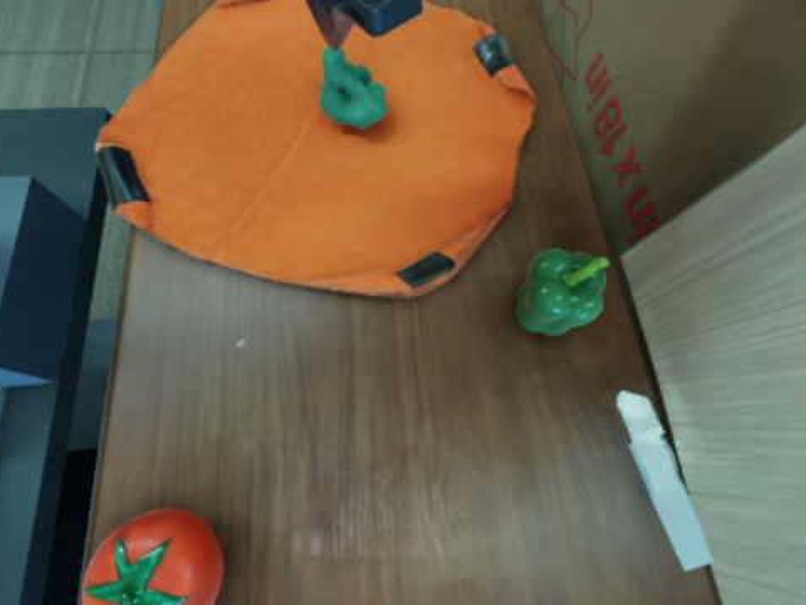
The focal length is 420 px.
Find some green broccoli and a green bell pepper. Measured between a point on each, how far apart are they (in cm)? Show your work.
Green broccoli: at (340, 103), depth: about 31.6 cm
Green bell pepper: at (563, 283), depth: about 24.4 cm
Gap across the image: about 20.0 cm
Depth gap = 31.6 - 24.4 = 7.2 cm
Total distance = sqrt(gap across the image^2 + depth gap^2) = sqrt(20.0^2 + 7.2^2) = 21.3 cm
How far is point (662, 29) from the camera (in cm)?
26.7
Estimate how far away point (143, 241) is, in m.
0.289
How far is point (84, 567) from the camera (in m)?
0.223
